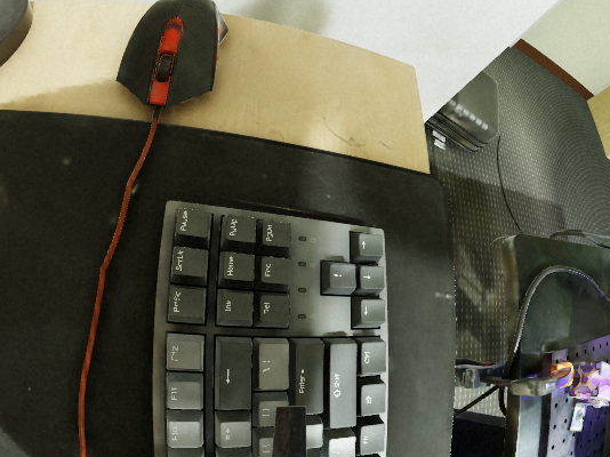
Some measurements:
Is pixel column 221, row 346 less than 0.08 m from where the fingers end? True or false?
true
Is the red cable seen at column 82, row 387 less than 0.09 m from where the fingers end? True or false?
false
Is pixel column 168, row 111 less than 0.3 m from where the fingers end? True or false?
true
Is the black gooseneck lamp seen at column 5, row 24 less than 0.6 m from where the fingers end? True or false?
true
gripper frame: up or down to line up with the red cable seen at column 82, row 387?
down
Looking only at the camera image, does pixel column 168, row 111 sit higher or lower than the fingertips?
higher
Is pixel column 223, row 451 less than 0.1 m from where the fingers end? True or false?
true
